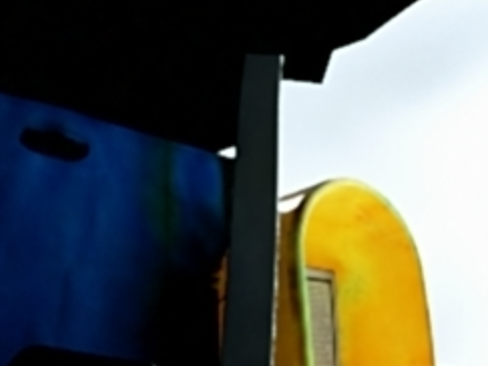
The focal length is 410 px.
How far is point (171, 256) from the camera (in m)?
0.386
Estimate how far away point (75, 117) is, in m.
0.359
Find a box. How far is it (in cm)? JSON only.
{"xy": [254, 268], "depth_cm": 13.7}
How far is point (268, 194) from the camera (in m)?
0.147
